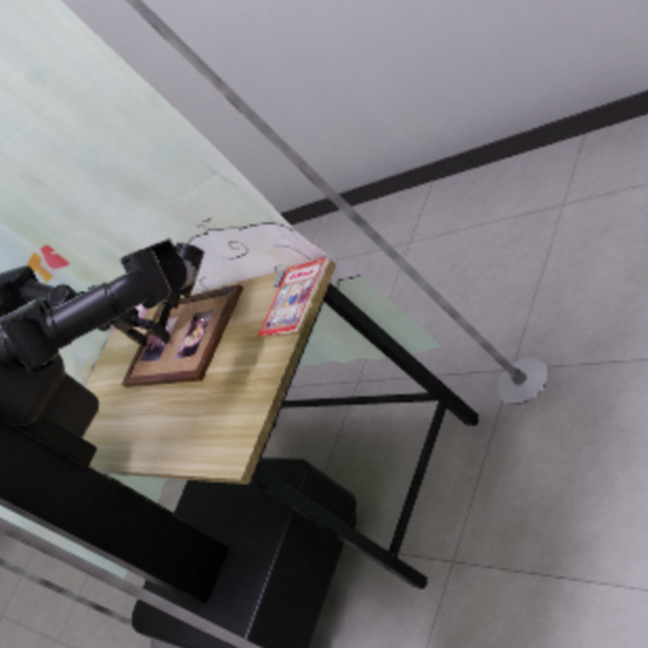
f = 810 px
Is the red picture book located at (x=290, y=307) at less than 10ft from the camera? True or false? True
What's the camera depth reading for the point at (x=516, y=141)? About 9.8ft
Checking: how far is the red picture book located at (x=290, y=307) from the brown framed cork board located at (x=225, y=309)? About 0.9ft
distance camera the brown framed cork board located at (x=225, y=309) About 7.2ft
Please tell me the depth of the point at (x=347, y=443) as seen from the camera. About 9.0ft
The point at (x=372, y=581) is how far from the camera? About 7.7ft
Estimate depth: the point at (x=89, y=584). About 10.8ft
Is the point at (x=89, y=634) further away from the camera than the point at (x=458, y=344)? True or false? True
